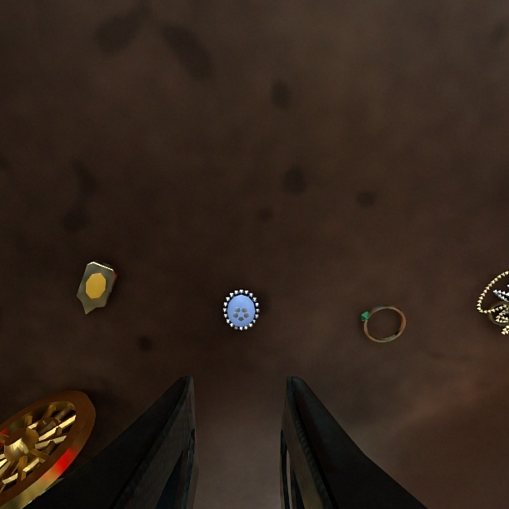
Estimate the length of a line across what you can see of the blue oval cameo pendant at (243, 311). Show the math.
Real size ≈ 1.5 cm
Edges: (223, 311), (259, 311)
Apparent size = 259 - 223 = 36 px
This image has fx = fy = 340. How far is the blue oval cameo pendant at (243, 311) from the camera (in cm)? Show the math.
Depth = focal length * real size / apparent size = 340 * 1.5 / 36 = 14.2 cm
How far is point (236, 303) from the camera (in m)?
0.141
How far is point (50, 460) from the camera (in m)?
0.121
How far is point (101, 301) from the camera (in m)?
0.141
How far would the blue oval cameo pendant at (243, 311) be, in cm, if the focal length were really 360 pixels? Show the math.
Depth = focal length * real size / apparent size = 360 * 1.5 / 36 = 15.0 cm
